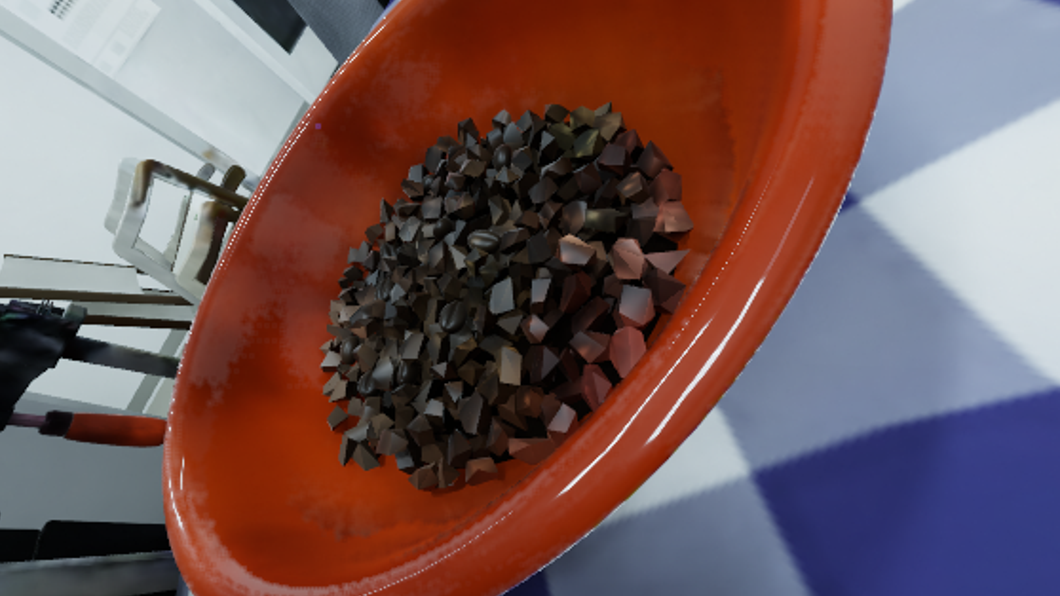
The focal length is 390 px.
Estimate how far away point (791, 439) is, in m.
0.070
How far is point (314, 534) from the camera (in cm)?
7.2
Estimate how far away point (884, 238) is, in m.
0.073
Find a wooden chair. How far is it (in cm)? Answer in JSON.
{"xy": [122, 287], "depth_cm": 125.8}
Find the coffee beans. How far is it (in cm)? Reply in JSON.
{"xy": [553, 213], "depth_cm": 9.8}
